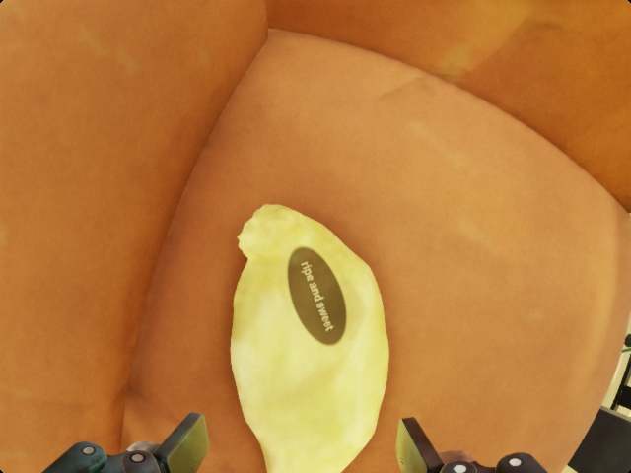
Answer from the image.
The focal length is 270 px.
Query: How far should the hand move laterally to line up with the yellow banana plush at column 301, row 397?
Result: 0.1 centimetres to the left
Query: How far must the end effector move forward until its tips are level with the yellow banana plush?
Result: 1.1 centimetres
Query: Determine whether the spot at column 401, row 180 is within 6.7 centimetres of the end-effector fingertips.
A) Yes
B) No
Result: B) No
Query: How far ahead, along the approach direction, is the spot at column 272, row 304 from the gripper fingers?
Result: 1.3 centimetres
Query: lateral/vertical alignment correction for the spot at column 205, row 173
A) 7.3 centimetres to the left / 14.3 centimetres up
B) 7.3 centimetres to the right / 14.3 centimetres down
C) 7.3 centimetres to the right / 14.3 centimetres up
D) 7.3 centimetres to the left / 14.3 centimetres down
Result: A) 7.3 centimetres to the left / 14.3 centimetres up
Query: how far is the yellow banana plush off the gripper line vertically in the hand cam
Result: 1.0 centimetres up
Query: How far should I advance the hand so its fingertips are level with the spot at column 205, row 173?
A) 5.8 centimetres
B) 3.1 centimetres
Result: A) 5.8 centimetres
